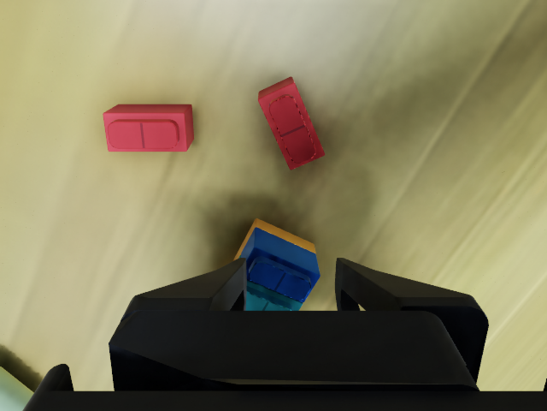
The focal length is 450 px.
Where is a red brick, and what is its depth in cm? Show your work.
Pixel: (287, 98)
Edge pixels: (273, 84), (307, 162)
Size in the image = sqrt((307 - 273)^2 + (162 - 84)^2) = 85 px
Physical size ≈ 3.4 cm
Depth = focal length * physical size / size in the image = 450 * 3.4 / 85 = 18.0 cm
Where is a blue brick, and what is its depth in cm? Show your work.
Pixel: (273, 265)
Edge pixels: (243, 249), (317, 282)
Size in the image = sqrt((317 - 243)^2 + (282 - 249)^2) = 81 px
Physical size ≈ 3.6 cm
Depth = focal length * physical size / size in the image = 450 * 3.6 / 81 = 20.0 cm
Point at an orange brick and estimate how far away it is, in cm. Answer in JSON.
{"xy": [271, 229], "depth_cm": 20.8}
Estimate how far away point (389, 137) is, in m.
0.198
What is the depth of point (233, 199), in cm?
20.8
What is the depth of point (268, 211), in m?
0.211
